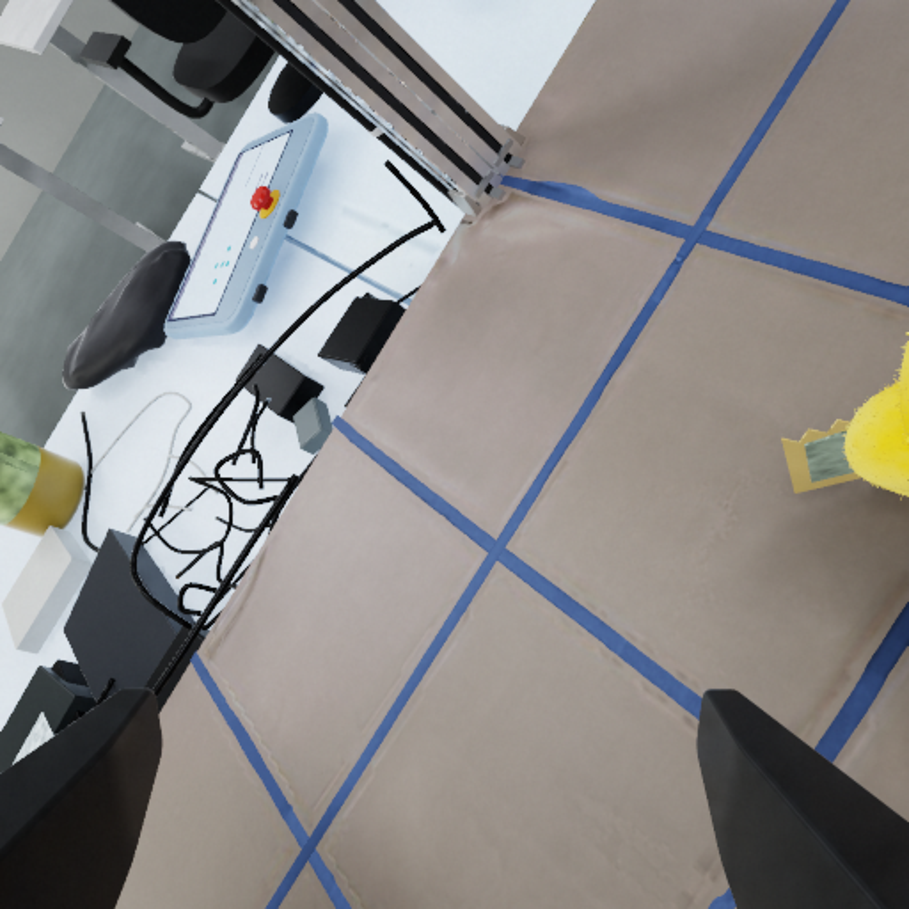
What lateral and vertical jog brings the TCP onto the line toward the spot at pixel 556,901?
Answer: 5.8 cm to the right / 32.1 cm down.
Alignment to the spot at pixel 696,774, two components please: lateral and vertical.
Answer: 12.6 cm to the right / 24.1 cm down.
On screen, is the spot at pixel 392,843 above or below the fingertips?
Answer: Below.
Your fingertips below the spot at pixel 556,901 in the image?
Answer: No.
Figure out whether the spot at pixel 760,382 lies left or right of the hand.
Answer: Right.
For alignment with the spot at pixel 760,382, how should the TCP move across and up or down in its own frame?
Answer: 17.9 cm to the right / 7.6 cm down.
